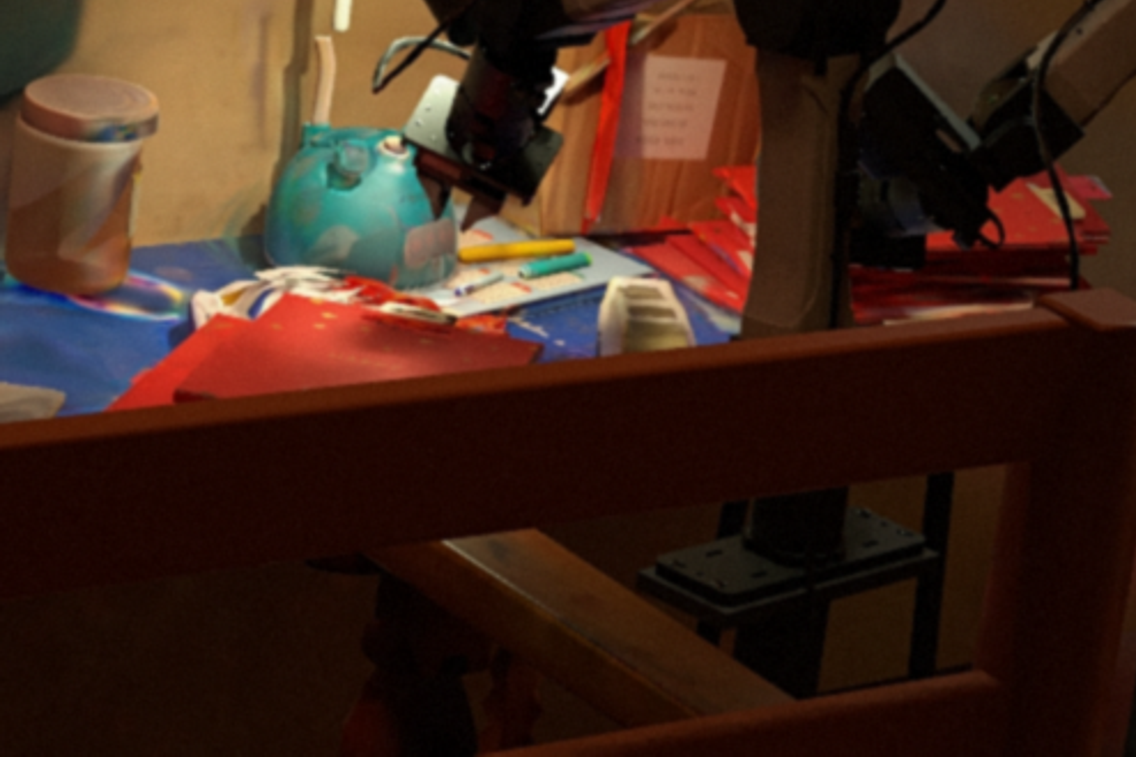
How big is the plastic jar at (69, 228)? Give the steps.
Actual size ≈ 11.7 cm
Edge pixels: (63, 294), (78, 142)
Size in the image = √((78 - 63)² + (294 - 142)²) = 153 px
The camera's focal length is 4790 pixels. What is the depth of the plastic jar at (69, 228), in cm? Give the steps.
Depth = focal length · actual size / size in the image = 4790 · 11.7 / 153 = 366.3 cm
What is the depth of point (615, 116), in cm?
371.1
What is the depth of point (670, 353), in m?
2.388
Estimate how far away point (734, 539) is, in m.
3.154
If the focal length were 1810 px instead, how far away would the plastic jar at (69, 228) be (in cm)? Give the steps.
Depth = focal length · actual size / size in the image = 1810 · 11.7 / 153 = 138.4 cm
